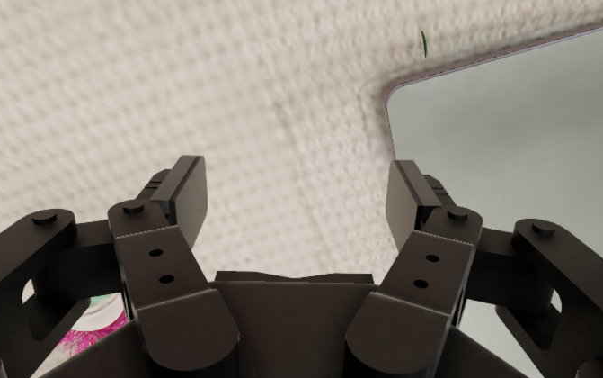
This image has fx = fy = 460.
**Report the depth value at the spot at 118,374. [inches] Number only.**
2.6

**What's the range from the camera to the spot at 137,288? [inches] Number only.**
3.0

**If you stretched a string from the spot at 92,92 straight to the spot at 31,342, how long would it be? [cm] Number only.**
15.8

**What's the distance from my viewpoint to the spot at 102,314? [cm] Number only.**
26.4

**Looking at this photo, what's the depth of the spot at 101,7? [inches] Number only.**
8.0

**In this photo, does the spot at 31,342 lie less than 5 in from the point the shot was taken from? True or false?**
true

